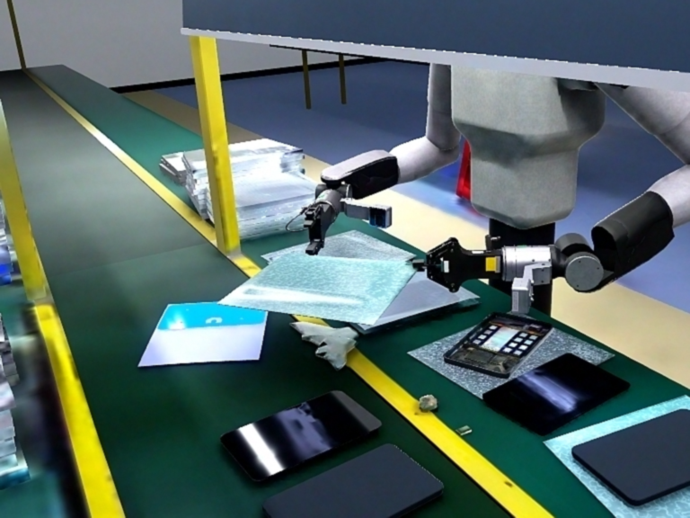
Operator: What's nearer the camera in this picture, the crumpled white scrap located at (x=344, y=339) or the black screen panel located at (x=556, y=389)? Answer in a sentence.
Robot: Pretty sure it's the black screen panel.
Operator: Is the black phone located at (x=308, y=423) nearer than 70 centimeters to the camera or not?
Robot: No.
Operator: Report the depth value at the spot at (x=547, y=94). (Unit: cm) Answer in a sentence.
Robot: I'd estimate 121.0 centimeters.
